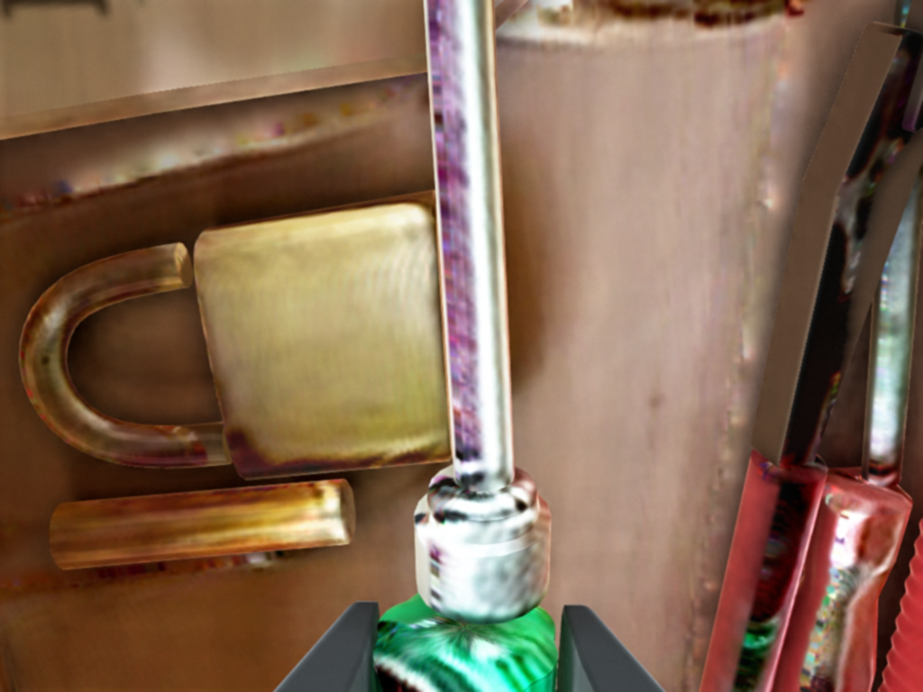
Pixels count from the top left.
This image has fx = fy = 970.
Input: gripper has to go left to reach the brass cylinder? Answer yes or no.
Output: Yes
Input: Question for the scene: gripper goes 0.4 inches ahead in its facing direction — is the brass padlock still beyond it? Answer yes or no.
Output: Yes
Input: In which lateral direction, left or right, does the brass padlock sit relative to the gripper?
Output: Left
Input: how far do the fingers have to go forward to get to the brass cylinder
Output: 1 inch
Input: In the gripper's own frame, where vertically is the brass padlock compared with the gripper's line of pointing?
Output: Up 1 inch
